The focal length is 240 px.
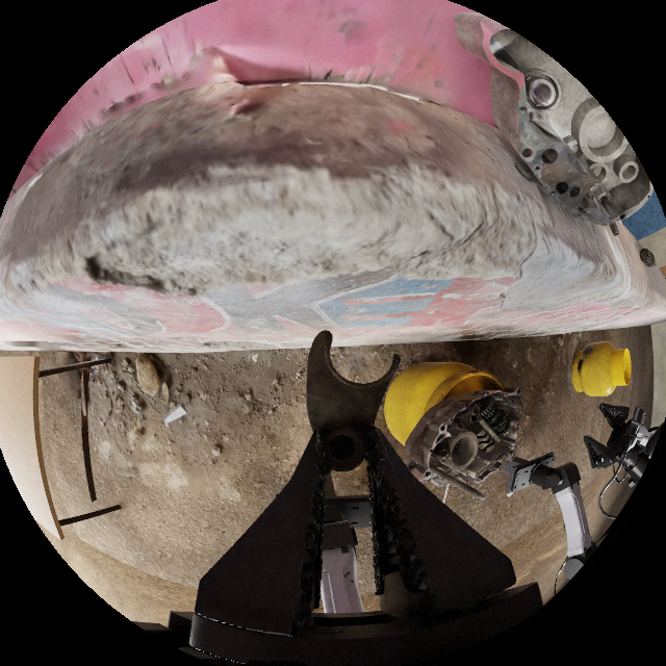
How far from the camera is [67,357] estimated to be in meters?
0.545

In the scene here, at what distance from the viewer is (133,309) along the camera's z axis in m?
0.190

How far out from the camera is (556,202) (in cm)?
15.0

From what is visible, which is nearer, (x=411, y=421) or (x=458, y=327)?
(x=458, y=327)

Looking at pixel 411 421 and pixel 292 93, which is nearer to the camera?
pixel 292 93

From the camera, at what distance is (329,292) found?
199 mm

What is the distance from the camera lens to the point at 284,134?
0.114 m

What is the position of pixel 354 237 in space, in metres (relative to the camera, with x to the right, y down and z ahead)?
(0.012, -0.053, 0.128)

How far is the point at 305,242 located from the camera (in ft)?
0.438

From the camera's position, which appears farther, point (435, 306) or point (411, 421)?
point (411, 421)

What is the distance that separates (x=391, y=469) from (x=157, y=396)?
824 millimetres

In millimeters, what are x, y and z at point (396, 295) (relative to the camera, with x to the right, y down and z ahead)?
(58, -35, 214)

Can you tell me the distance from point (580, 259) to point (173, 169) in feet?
1.143

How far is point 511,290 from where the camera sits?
22.2cm

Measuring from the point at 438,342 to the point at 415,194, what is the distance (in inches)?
26.63

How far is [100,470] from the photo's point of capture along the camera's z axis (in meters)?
0.533

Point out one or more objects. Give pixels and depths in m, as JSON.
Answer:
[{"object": "yellow container", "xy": [593, 360], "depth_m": 0.652}, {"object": "big tan stone", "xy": [146, 369], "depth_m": 0.575}, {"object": "shift fork", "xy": [339, 395], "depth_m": 0.099}]

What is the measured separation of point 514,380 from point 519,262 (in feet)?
2.764
